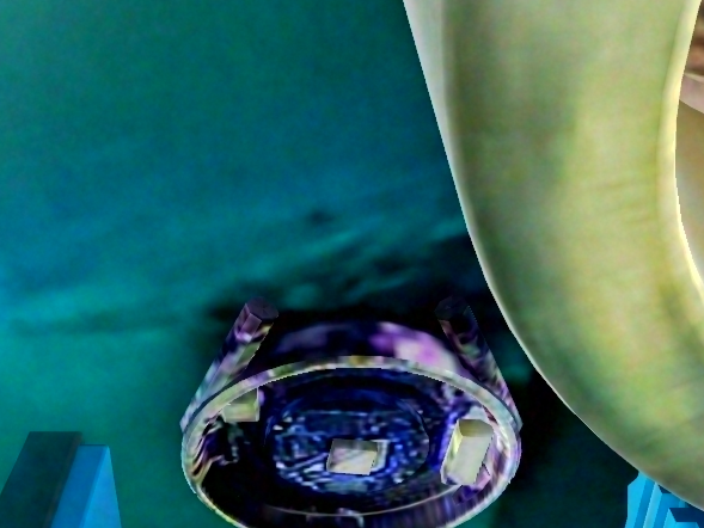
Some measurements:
The depth of the point at (x=342, y=473) exceeds that of the point at (x=328, y=26) by 37 millimeters.
Comparing the point at (x=353, y=403) and the point at (x=47, y=121), the smaller distance from the camera belongs to the point at (x=47, y=121).
The distance from the camera to the point at (x=187, y=75) is 80 millimeters.
Of the point at (x=133, y=459) and the point at (x=32, y=497), the camera is closer to the point at (x=32, y=497).
The segment joining the point at (x=328, y=26) and the point at (x=47, y=121) has a length of 28 millimeters.
A string stretched from the point at (x=32, y=497) to the point at (x=187, y=75) would measure 44 millimeters.
